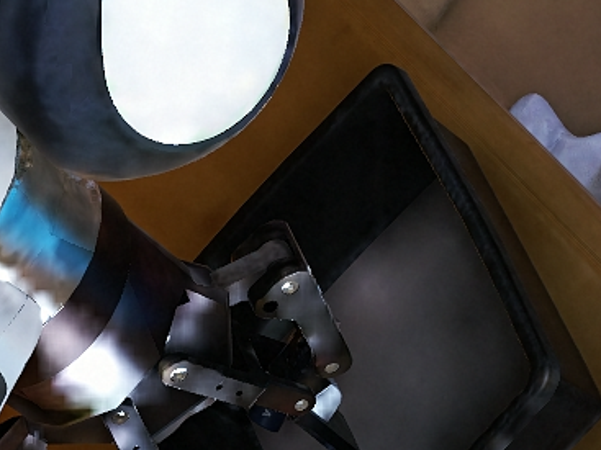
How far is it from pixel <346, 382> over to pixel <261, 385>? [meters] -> 0.15 m
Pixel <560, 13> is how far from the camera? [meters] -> 1.70 m
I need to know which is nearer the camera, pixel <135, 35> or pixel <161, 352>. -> pixel <135, 35>
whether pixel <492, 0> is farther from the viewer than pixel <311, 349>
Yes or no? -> yes
